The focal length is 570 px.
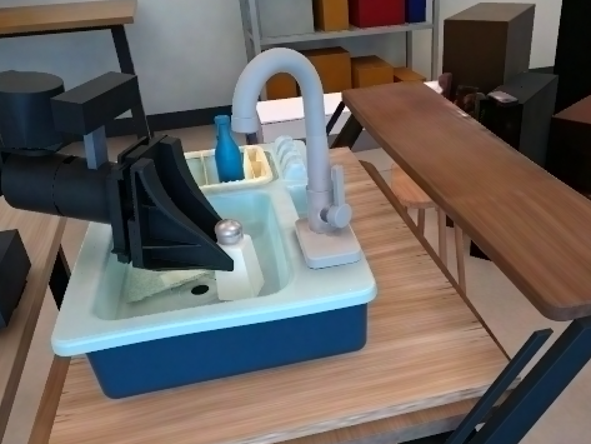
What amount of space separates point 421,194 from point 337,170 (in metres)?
0.895

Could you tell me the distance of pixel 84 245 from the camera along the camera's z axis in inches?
23.45

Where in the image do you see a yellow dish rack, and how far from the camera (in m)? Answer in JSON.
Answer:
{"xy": [256, 171], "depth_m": 0.752}

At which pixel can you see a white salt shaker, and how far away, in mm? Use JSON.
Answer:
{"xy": [243, 247], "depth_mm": 529}

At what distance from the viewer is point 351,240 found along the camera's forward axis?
529 mm

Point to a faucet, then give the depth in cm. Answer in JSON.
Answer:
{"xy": [256, 73], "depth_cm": 44.4}

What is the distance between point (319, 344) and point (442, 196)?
211 mm

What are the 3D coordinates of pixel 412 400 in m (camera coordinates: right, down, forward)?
(0.098, 0.150, 0.465)

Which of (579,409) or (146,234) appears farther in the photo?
(579,409)

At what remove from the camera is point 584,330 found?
15.92 inches

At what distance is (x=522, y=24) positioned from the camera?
1.937m

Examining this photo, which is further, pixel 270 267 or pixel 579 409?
pixel 579 409

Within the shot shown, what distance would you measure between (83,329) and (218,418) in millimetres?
128

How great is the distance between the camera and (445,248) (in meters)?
1.436

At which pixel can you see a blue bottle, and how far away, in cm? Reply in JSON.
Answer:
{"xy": [225, 150], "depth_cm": 69.2}

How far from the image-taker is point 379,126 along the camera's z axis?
819 millimetres

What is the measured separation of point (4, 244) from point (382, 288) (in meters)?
0.458

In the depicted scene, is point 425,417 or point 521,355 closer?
point 521,355

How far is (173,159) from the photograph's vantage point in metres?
0.534

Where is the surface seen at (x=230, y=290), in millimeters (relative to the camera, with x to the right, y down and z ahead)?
(-60, 65, 545)

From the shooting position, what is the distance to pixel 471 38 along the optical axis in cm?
183.4
